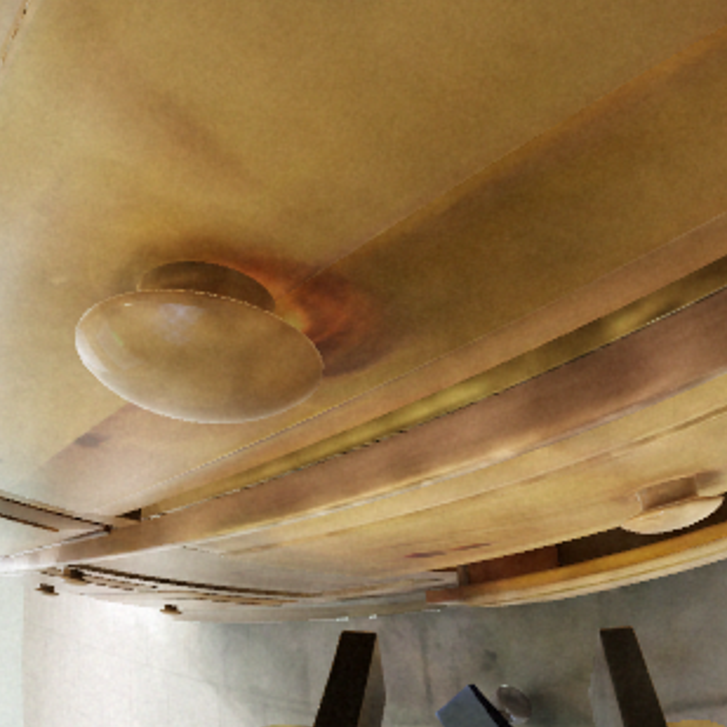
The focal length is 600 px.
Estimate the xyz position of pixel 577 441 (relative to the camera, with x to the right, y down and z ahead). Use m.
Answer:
(0.067, 0.026, 0.182)

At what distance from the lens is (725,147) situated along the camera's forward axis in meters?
0.072

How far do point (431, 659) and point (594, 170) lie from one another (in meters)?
0.936

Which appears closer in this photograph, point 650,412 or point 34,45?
point 34,45

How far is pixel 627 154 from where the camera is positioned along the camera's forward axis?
75 millimetres

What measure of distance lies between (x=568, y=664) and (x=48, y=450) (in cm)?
72.5

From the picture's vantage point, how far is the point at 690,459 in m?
0.198

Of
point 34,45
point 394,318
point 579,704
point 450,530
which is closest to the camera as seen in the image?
point 34,45

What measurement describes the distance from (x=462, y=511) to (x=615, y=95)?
0.646ft

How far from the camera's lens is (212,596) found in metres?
0.817

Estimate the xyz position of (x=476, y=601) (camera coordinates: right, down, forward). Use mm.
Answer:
(84, 198, 461)

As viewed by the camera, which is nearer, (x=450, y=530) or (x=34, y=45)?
(x=34, y=45)

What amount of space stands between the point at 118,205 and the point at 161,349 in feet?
0.076

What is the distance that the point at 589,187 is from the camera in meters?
0.081

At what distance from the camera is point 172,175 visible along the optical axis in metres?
0.081

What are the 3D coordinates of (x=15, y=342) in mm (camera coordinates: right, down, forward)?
(-84, -1, 128)

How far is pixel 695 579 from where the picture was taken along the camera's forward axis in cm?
60.8

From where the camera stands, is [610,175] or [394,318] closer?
[610,175]

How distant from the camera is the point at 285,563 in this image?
361 millimetres

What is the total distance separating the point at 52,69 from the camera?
63mm

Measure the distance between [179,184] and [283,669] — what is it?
123.6cm

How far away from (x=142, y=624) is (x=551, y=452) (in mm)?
1816

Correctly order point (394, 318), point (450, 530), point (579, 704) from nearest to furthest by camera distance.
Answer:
point (394, 318), point (450, 530), point (579, 704)
